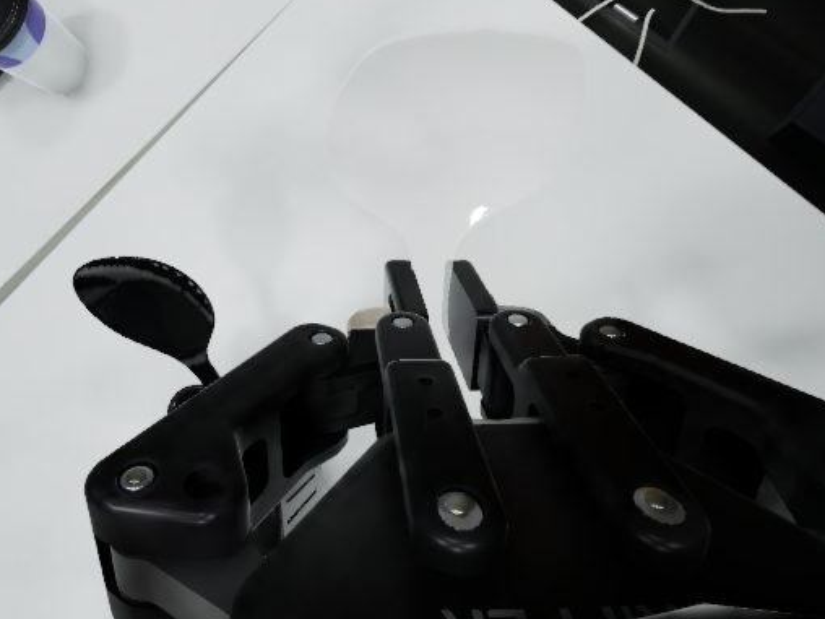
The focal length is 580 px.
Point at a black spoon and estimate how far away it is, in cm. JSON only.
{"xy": [117, 294], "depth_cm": 27.5}
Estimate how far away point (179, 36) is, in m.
0.494
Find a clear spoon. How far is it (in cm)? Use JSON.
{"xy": [408, 155], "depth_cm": 14.9}
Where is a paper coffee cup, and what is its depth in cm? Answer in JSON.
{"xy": [36, 41], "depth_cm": 44.4}
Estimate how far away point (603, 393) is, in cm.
9.4
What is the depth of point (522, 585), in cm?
7.0
